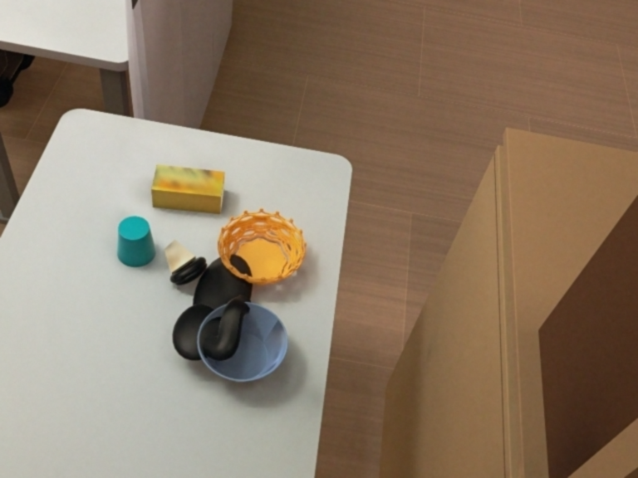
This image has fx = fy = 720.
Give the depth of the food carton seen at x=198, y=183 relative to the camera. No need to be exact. 1.3 m
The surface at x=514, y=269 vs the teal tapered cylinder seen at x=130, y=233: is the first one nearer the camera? yes
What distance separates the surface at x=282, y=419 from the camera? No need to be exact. 1.1 m
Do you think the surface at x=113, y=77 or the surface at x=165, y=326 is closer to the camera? the surface at x=165, y=326
